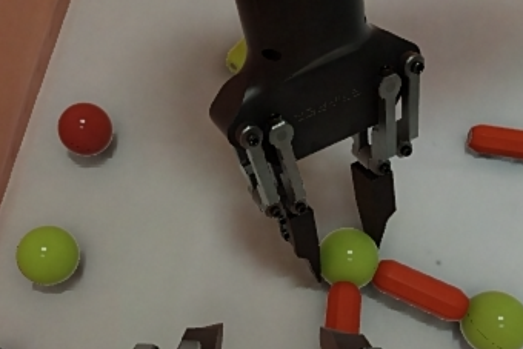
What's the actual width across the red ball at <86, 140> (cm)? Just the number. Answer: 3.4
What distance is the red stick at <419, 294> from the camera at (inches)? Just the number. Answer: 10.8
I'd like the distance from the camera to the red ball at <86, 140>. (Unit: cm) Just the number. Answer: 32.2
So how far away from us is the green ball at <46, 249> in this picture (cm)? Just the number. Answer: 28.4
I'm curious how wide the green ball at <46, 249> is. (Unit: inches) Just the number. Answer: 1.3
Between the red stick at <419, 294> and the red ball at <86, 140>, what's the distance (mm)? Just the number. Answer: 216
